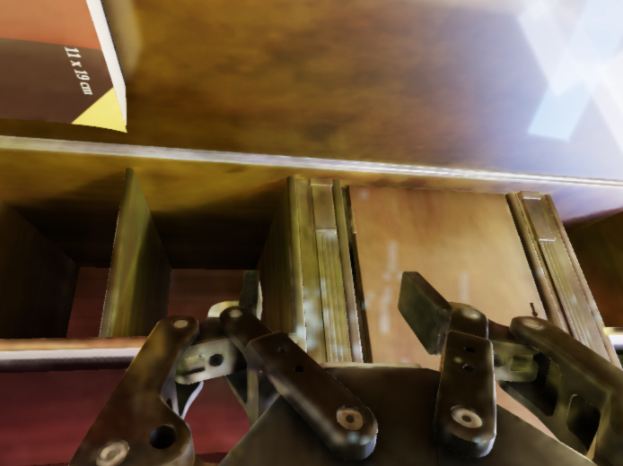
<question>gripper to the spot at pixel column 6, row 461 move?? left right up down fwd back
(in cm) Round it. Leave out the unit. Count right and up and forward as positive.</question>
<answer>[-32, -27, +11]</answer>
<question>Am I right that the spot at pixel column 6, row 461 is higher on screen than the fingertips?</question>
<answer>no</answer>
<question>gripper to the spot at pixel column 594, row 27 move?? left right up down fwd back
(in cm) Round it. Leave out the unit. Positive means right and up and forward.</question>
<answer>[+13, +12, +4]</answer>
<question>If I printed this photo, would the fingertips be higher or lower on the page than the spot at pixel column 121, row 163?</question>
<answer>lower</answer>
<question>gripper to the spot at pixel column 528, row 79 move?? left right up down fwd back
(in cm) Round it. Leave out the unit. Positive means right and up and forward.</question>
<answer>[+12, +10, +6]</answer>
